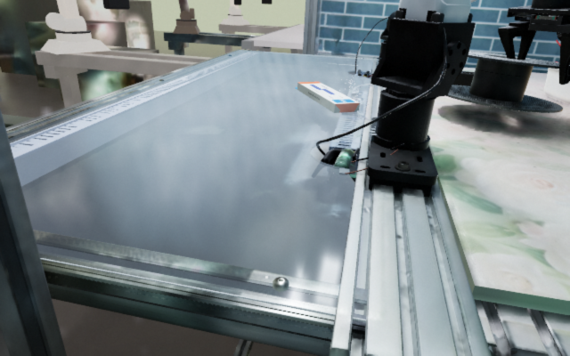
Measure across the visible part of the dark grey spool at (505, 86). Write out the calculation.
Physical size ≈ 7.0 cm
Endpoints: (503, 108), (510, 58)
Size in pixels = √((510 - 503)² + (108 - 58)²) = 50 px
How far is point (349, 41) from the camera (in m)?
1.316
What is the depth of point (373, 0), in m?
1.249
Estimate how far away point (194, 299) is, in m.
0.258
